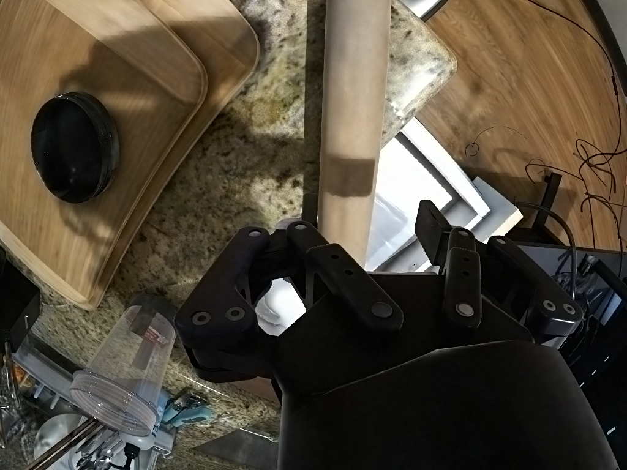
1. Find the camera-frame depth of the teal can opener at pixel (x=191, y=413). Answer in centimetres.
42.8 cm
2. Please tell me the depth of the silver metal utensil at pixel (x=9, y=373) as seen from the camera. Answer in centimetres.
22.8 cm
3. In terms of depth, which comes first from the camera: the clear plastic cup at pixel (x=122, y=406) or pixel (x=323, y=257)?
pixel (x=323, y=257)
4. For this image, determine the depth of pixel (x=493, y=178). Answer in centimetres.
112.7 cm
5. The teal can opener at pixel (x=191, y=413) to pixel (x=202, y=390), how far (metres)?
0.050 m
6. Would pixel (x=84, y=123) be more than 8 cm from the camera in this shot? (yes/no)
yes
